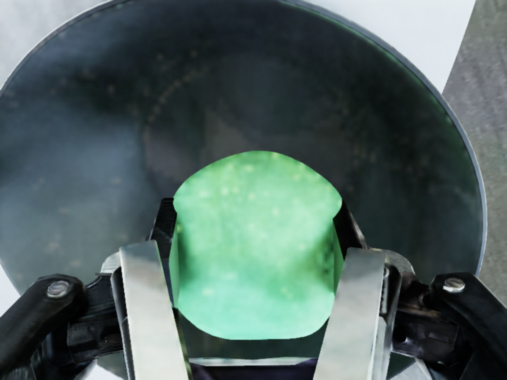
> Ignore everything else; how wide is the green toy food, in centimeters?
Approximately 4.8 centimetres
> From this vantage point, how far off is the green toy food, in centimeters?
Approximately 16.1 centimetres
